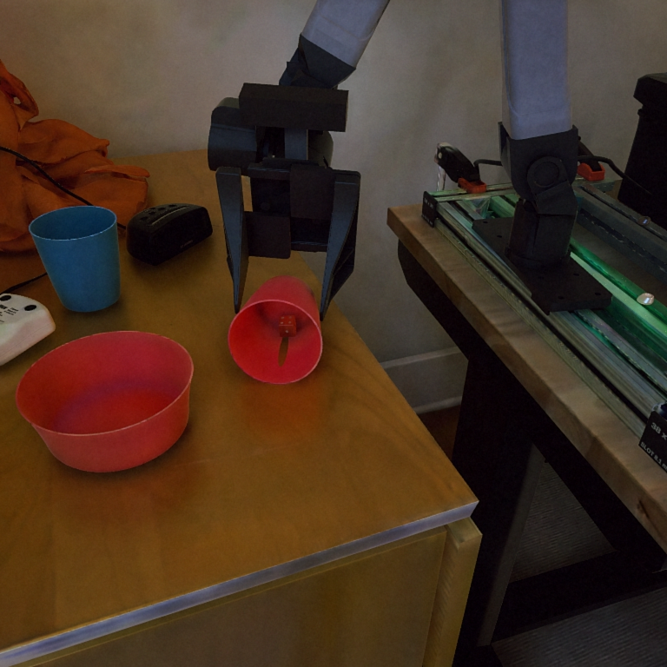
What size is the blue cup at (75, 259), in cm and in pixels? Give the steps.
Physical size: about 10.4 cm
Opposite edges: (70, 206), (80, 311)
Size in the image = sqrt((80 - 70)^2 + (311 - 206)^2) = 105 px
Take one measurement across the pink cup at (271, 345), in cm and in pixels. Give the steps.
Physical size: about 9.2 cm
Opposite edges: (248, 375), (314, 293)
Size in the image = sqrt((314 - 248)^2 + (375 - 293)^2) = 105 px
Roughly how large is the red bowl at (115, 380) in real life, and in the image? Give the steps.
Physical size: about 11.6 cm
Opposite edges: (15, 401), (188, 401)
Size in the image = 188 - 15 = 173 px
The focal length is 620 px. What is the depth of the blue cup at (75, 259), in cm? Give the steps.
Depth = focal length * physical size / size in the image = 620 * 10.4 / 105 = 61.4 cm
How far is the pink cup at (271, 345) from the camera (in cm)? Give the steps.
Depth = focal length * physical size / size in the image = 620 * 9.2 / 105 = 54.3 cm
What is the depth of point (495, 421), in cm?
71.3
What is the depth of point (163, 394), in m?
0.495
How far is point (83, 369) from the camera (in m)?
0.484
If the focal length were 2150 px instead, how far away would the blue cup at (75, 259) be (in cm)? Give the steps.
Depth = focal length * physical size / size in the image = 2150 * 10.4 / 105 = 213.0 cm
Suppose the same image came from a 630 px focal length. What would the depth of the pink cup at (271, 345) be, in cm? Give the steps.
Depth = focal length * physical size / size in the image = 630 * 9.2 / 105 = 55.2 cm
